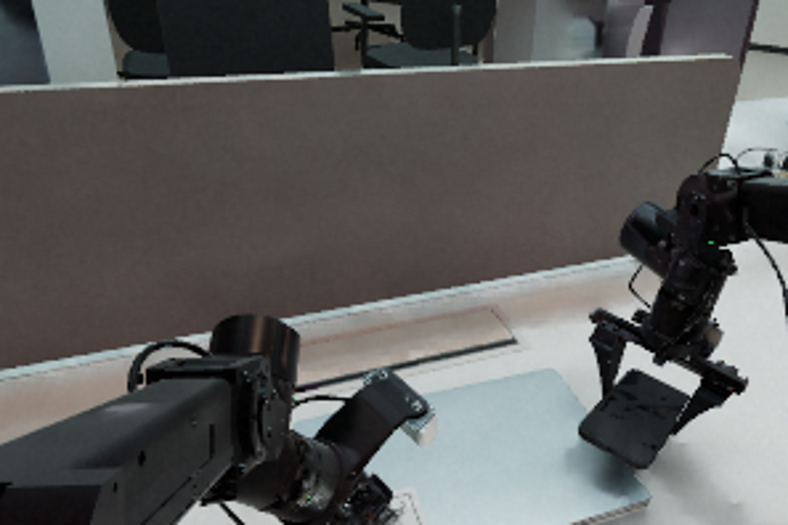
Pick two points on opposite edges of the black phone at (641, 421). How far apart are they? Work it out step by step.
True size ≈ 8.1 cm
Edge pixels: (602, 399), (670, 437)
Apparent size = √((670 − 602)² + (437 − 399)²) = 78 px
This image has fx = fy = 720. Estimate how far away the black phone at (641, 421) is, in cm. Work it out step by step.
Depth = focal length × true size ÷ apparent size = 720 × 8.1 ÷ 78 = 74.8 cm
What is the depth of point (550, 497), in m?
0.723
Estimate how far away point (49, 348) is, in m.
0.832
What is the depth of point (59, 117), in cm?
72.0
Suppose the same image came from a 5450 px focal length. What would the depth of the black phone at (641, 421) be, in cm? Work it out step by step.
Depth = focal length × true size ÷ apparent size = 5450 × 8.1 ÷ 78 = 566.0 cm
